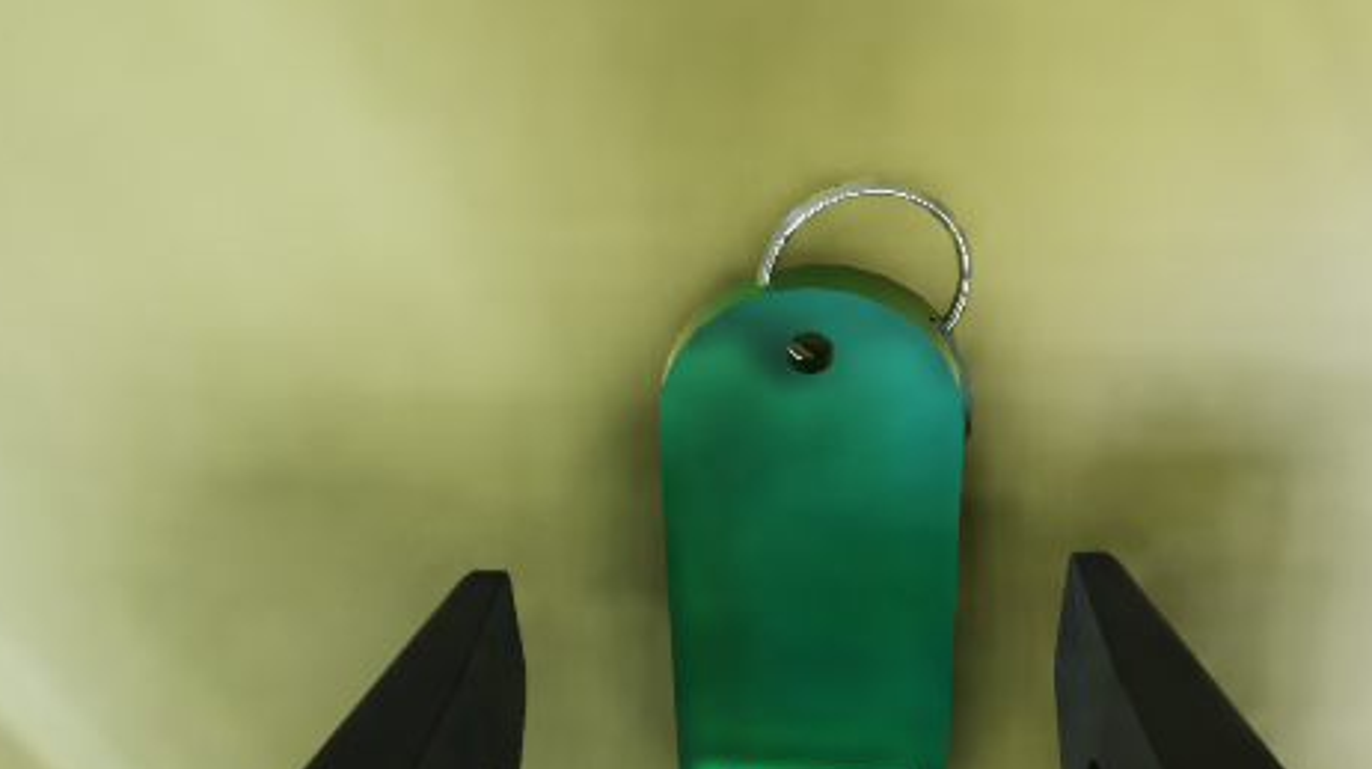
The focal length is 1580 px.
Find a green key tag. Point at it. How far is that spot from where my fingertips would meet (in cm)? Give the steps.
Where the fingertips would meet: pixel (786, 616), depth ≈ 12.3 cm
Green key tag: pixel (853, 577), depth ≈ 12.3 cm
Ahead = object depth - fingertip depth = 12.3 - 12.3 = 0.0 cm
Right of the fingertips ≈ 0.5 cm
Down from the fingertips ≈ -0.3 cm
Straight-line distance = sqrt(ahead^2 + right^2 + down^2) = sqrt(0.0^2 + 0.5^2 + (-0.3)^2) = 0.6 cm
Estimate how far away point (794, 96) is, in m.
0.111
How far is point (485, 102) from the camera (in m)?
0.111
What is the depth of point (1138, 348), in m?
0.120
